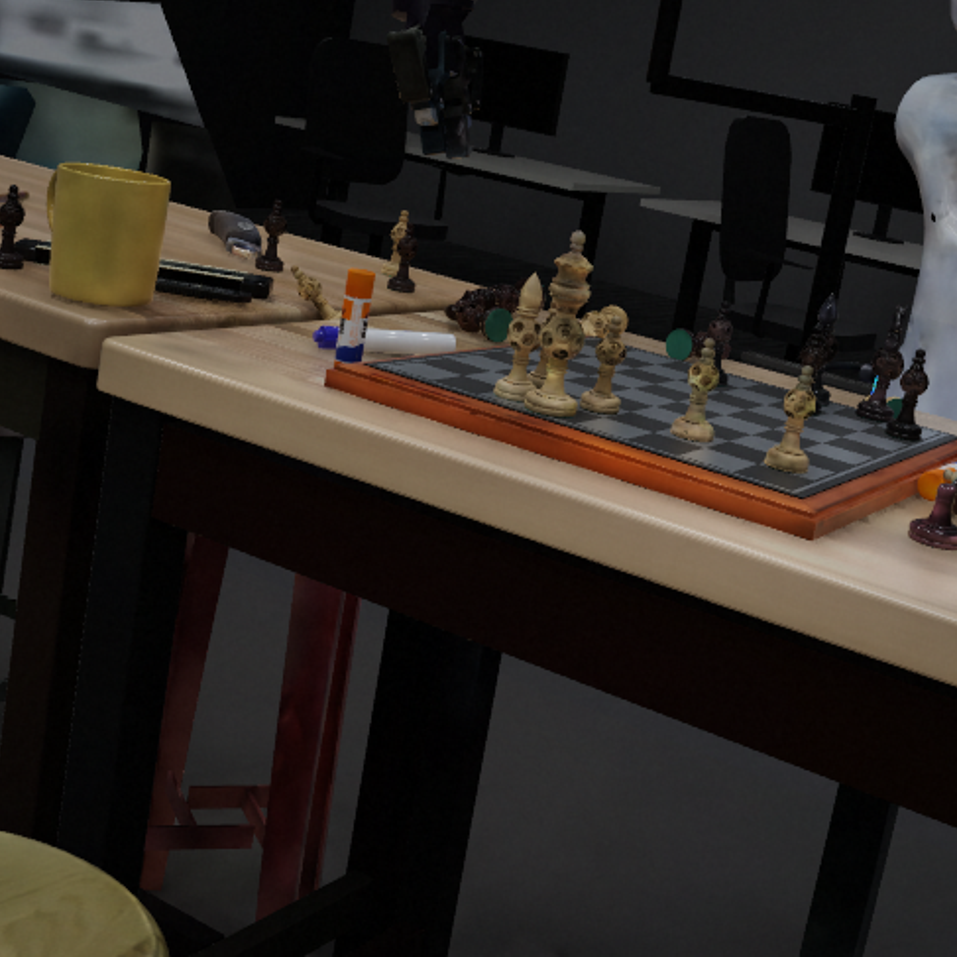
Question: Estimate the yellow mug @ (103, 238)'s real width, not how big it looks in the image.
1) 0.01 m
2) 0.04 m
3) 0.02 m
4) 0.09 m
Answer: 4

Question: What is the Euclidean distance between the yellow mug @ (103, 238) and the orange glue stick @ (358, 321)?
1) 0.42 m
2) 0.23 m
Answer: 2

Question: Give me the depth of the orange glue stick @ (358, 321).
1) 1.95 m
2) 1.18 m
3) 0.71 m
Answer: 2

